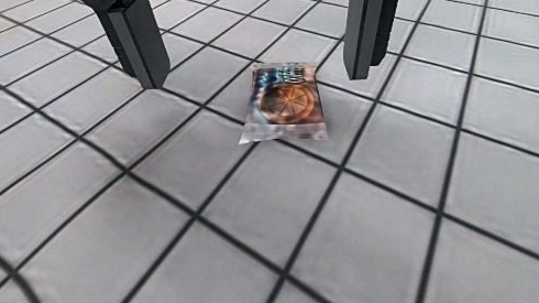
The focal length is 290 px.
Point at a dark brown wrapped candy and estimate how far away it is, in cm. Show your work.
Pixel: (271, 111)
Edge pixels: (247, 103), (319, 100)
Size in pixels = sqrt((319 - 247)^2 + (103 - 100)^2) = 72 px
Actual size ≈ 3.6 cm
Distance from the camera = focal length * actual size / size in pixels = 290 * 3.6 / 72 = 14.5 cm
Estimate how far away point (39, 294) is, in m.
0.089
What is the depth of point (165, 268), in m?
0.096
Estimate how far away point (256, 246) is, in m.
0.100
